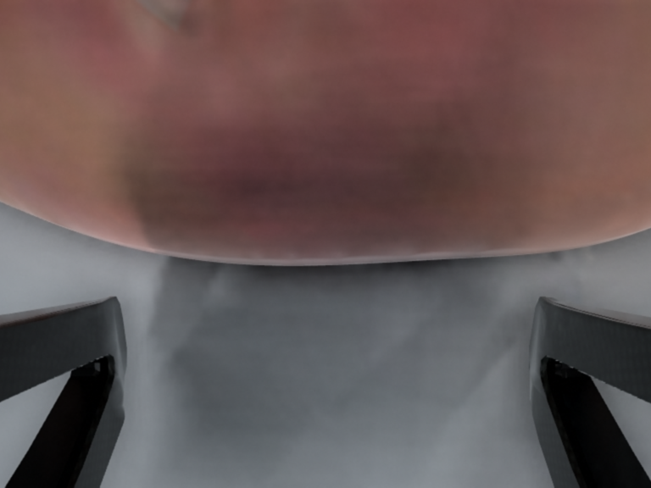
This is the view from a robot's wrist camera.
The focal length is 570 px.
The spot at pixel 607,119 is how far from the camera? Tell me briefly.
Its depth is about 8.4 centimetres.
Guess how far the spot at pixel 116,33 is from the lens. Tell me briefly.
I'd estimate 8.0 centimetres.
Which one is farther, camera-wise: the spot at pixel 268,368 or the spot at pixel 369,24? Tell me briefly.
That would be the spot at pixel 268,368.
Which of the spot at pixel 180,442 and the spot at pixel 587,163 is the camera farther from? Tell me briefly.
I'd go with the spot at pixel 180,442.
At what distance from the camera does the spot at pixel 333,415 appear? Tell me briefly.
Roughly 11.5 centimetres.
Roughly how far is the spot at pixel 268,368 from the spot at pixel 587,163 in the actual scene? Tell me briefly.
My estimate is 7.0 centimetres.
